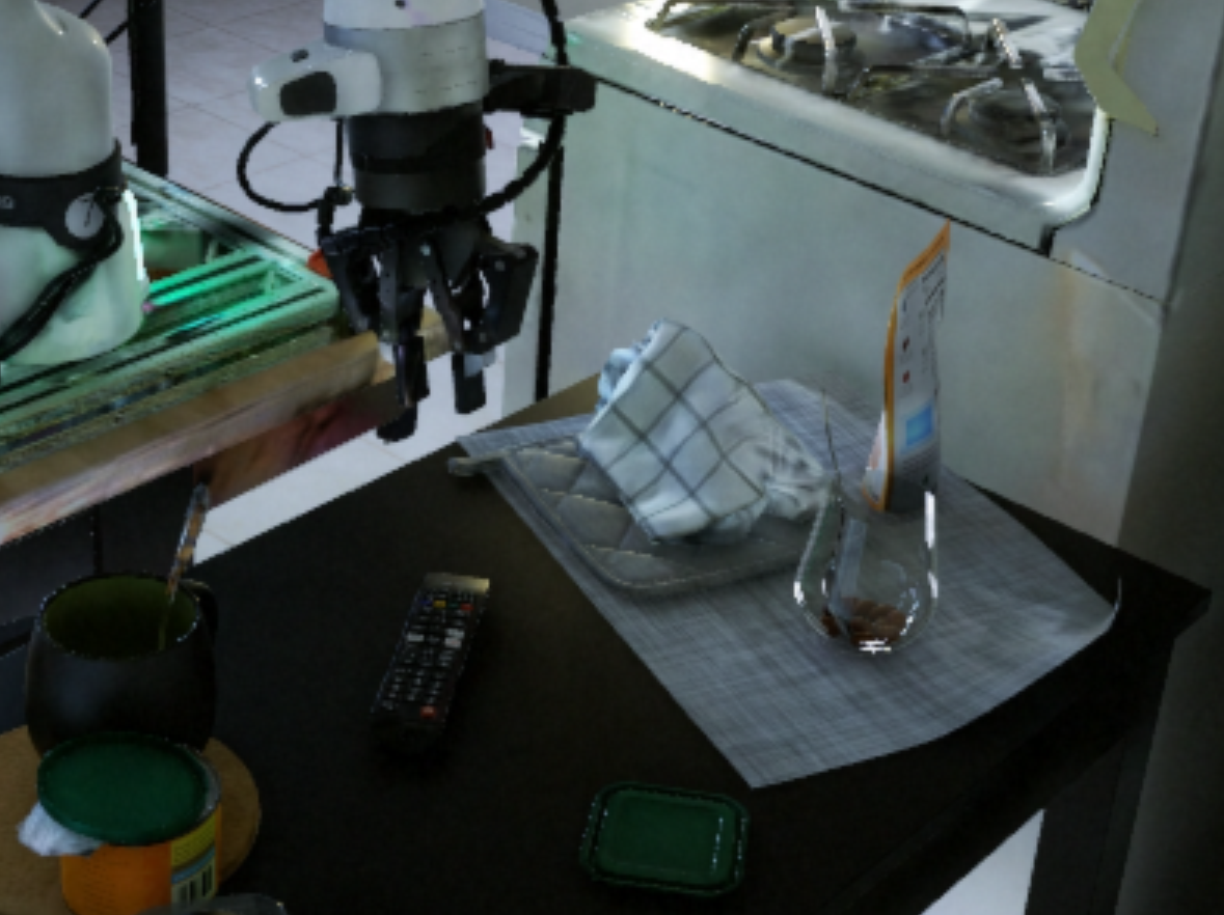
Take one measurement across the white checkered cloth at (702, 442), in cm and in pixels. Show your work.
Physical size ≈ 12.1 cm
Opposite edges: (627, 506), (759, 395)
Size in the image = √((759 − 627)² + (506 − 395)²) = 172 px
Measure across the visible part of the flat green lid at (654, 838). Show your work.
Physical size ≈ 9.2 cm
Opposite edges: (586, 829), (747, 852)
Size in the image = √((747 − 586)² + (852 − 829)²) = 163 px
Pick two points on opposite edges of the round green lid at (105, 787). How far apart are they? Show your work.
Physical size ≈ 8.7 cm
Opposite edges: (38, 787), (207, 787)
Size in the image = 207 − 38 = 169 px
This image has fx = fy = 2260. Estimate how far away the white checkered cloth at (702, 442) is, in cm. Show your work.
Distance from the camera = focal length × physical size / size in the image = 2260 × 12.1 / 172 = 159.0 cm
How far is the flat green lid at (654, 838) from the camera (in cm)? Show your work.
Distance from the camera = focal length × physical size / size in the image = 2260 × 9.2 / 163 = 127.6 cm
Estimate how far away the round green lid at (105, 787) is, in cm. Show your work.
Distance from the camera = focal length × physical size / size in the image = 2260 × 8.7 / 169 = 116.3 cm
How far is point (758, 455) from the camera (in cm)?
154.7
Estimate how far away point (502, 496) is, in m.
1.61
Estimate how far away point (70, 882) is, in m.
1.18
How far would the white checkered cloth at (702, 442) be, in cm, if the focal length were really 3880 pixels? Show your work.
Distance from the camera = focal length × physical size / size in the image = 3880 × 12.1 / 172 = 273.0 cm
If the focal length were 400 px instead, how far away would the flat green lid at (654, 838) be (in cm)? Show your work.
Distance from the camera = focal length × physical size / size in the image = 400 × 9.2 / 163 = 22.6 cm
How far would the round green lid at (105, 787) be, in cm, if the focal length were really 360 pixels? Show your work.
Distance from the camera = focal length × physical size / size in the image = 360 × 8.7 / 169 = 18.5 cm
